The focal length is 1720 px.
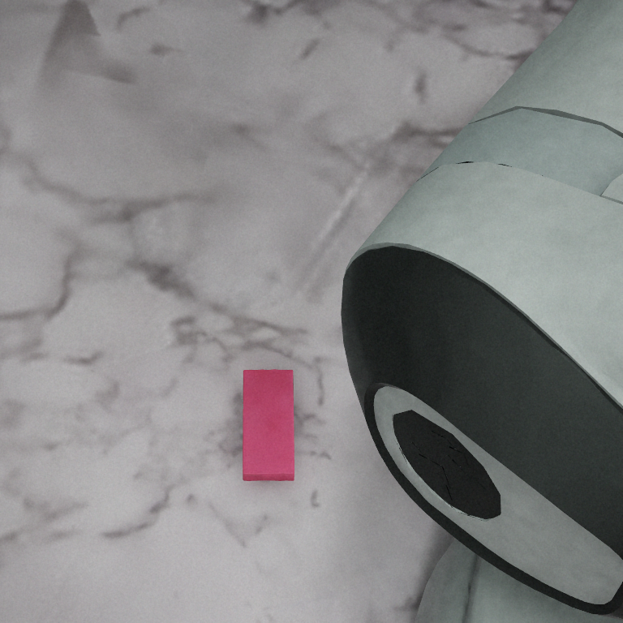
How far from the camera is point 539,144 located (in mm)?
380

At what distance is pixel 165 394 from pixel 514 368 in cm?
30.4

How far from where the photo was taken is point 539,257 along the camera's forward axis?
0.359 meters

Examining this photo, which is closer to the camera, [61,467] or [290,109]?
[61,467]

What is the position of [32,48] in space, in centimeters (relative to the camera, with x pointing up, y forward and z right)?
(11.1, 72.8, -11.8)

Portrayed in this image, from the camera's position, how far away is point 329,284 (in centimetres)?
67.2

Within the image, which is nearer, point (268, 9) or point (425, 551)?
point (425, 551)

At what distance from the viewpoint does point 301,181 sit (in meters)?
0.697

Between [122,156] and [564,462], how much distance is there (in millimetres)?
380

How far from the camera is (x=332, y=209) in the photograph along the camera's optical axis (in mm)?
690

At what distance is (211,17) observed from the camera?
0.739 meters

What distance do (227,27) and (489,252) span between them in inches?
15.59

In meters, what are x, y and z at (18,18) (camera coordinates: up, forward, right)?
(0.125, 0.736, -0.125)

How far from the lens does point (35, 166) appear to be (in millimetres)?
697

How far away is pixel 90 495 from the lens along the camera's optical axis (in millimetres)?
623

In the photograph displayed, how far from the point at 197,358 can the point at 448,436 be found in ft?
0.944

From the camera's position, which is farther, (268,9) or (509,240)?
(268,9)

